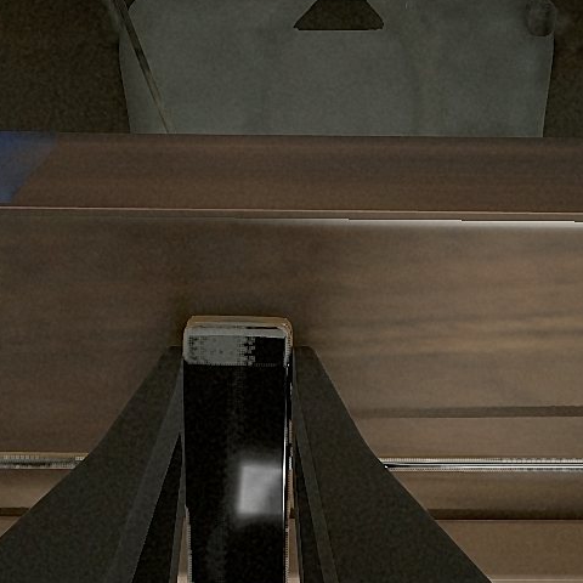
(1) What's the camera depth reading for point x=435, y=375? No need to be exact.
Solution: 5 inches, roughly.
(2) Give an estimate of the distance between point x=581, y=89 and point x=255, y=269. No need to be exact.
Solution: Around 41 inches, point to point.
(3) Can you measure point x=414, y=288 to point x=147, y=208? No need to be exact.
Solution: ~2 inches
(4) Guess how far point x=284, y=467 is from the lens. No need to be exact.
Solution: I'd estimate 5 inches.
